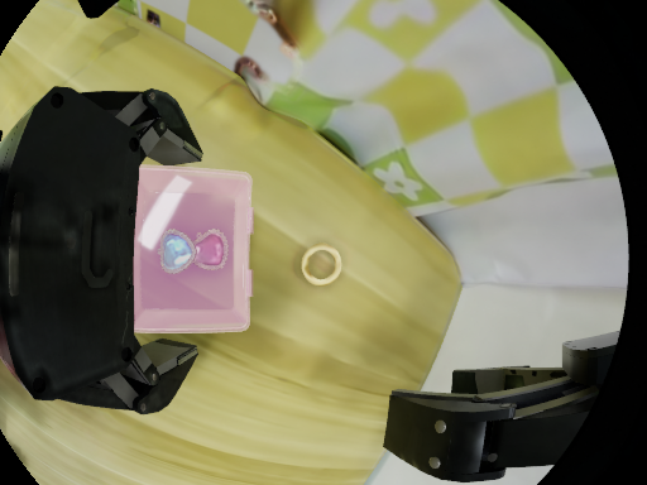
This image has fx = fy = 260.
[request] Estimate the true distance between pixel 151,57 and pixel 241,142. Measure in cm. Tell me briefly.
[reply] Roughly 13.8 centimeters.
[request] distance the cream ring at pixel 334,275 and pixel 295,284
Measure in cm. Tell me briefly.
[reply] Around 3.7 centimeters, point to point.
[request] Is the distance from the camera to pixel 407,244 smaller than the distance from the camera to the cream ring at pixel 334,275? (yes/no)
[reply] no
